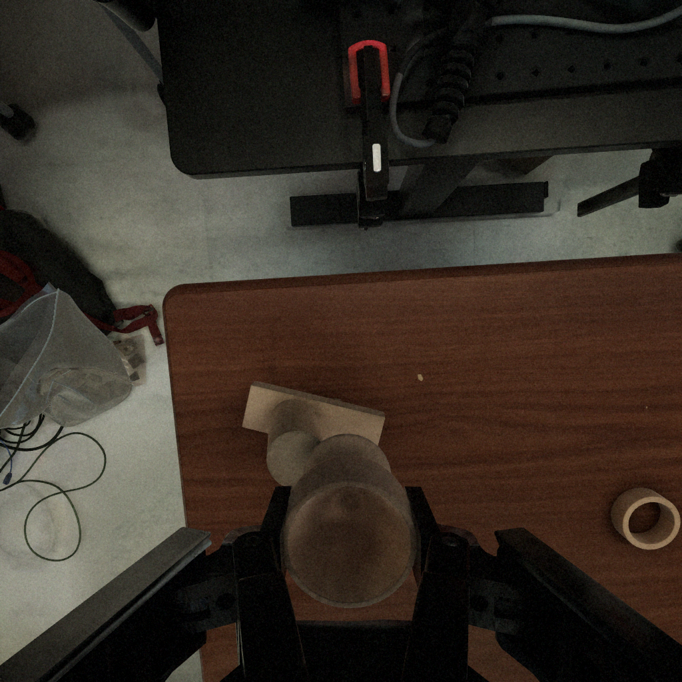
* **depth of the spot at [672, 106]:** 31.1 cm.
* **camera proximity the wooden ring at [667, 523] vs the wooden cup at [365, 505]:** The wooden cup.
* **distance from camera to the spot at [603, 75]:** 30.0 cm.
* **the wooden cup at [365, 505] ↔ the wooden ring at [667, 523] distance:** 27.6 cm.
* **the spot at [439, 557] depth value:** 11.8 cm.
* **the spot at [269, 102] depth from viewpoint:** 32.2 cm.
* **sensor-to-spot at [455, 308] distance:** 30.3 cm.
